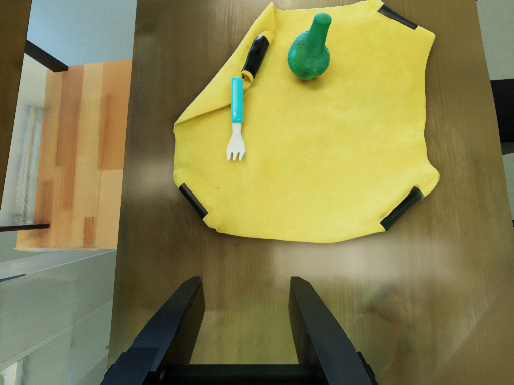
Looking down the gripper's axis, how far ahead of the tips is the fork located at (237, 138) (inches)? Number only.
4.5
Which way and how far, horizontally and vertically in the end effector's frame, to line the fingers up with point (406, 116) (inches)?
right by 6.9, up by 5.1
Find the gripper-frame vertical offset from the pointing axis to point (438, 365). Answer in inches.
down by 4.5
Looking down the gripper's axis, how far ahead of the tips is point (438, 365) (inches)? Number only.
1.2
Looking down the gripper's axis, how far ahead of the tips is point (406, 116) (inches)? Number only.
4.1
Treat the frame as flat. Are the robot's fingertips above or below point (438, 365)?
above
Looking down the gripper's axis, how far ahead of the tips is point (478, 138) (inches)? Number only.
3.6
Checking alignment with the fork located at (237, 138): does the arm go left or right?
left
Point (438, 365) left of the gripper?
nope
